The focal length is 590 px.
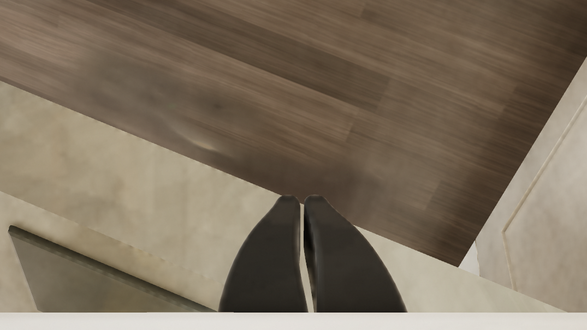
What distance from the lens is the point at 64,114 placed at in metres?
0.29

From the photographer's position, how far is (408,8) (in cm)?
68.8

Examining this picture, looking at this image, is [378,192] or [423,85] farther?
[378,192]

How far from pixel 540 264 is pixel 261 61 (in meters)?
0.42

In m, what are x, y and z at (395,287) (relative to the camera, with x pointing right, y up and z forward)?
(0.023, -0.028, 0.135)

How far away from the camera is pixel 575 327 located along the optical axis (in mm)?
104

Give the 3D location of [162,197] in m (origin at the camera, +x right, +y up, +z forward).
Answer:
(-0.061, -0.015, 0.273)

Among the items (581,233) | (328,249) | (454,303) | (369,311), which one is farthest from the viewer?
(581,233)

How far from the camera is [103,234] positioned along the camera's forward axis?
0.26 metres

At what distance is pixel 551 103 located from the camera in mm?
702

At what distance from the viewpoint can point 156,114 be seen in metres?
0.82

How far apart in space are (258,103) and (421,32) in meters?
0.23

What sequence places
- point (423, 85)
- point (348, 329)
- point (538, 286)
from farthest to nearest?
1. point (423, 85)
2. point (538, 286)
3. point (348, 329)

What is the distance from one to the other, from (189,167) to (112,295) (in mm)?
78

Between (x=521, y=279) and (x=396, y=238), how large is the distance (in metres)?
0.30

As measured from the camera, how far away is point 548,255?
496 millimetres

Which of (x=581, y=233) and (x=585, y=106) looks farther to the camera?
(x=585, y=106)

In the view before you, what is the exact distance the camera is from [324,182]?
810 mm

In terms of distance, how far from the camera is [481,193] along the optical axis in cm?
77.0

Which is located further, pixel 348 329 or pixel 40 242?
pixel 40 242

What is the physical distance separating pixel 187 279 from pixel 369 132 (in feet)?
1.75

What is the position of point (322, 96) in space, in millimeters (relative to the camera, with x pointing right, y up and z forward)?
(38, 88, 757)

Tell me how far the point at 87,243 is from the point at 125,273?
0.079ft
